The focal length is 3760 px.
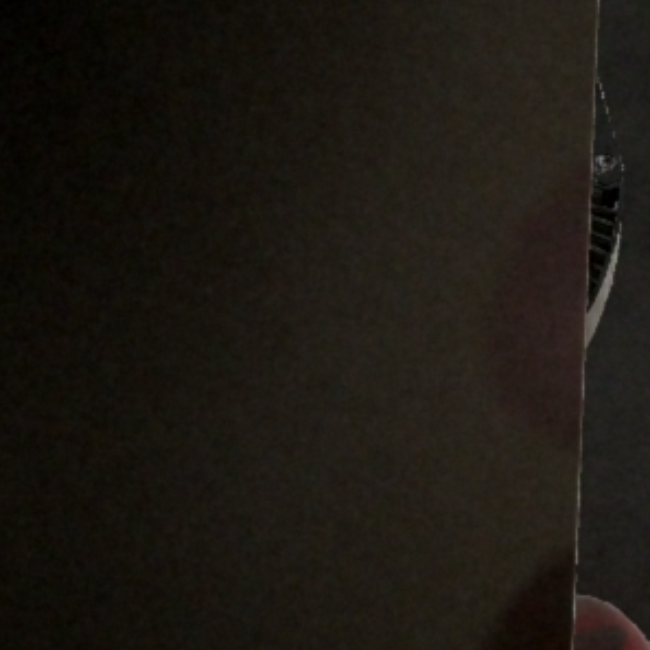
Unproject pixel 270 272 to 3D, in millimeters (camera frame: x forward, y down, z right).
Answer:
(762, -11, -11)

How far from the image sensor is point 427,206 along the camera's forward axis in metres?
0.777

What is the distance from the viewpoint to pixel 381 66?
2.496 ft

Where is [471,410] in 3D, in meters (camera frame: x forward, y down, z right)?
(0.798, 0.018, 0.031)

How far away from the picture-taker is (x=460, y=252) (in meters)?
0.785

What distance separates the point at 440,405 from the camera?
79.4cm

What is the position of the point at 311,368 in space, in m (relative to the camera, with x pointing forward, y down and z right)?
(0.775, 0.009, -0.003)

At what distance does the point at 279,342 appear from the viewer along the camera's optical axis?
76.9 cm

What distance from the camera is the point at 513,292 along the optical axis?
0.794 metres

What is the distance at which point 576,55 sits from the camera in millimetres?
784

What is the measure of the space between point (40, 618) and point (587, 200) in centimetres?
14.7

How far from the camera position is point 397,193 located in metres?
0.772

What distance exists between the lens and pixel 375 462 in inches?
31.10
